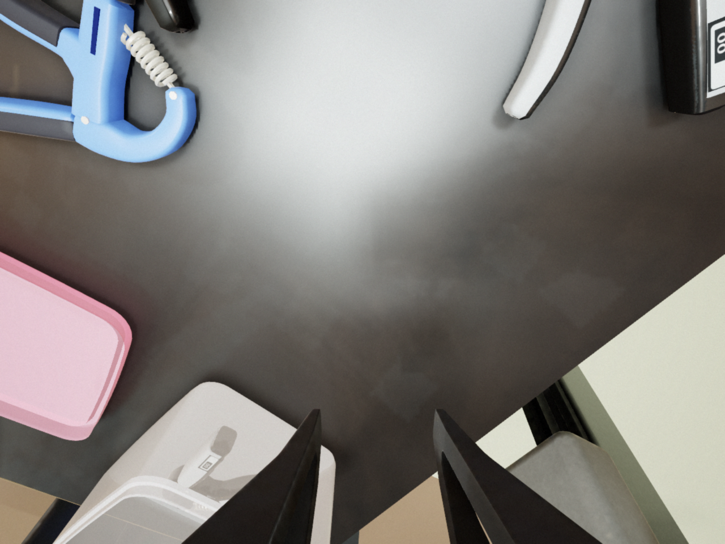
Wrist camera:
depth at the point at column 349, row 515: 44.2 cm
spatial distance the point at column 123, row 209 to the point at column 439, row 154: 22.2 cm
distance camera to the point at column 397, row 89: 21.0 cm
the point at column 201, row 289 distance from the point at column 349, row 515: 33.9 cm
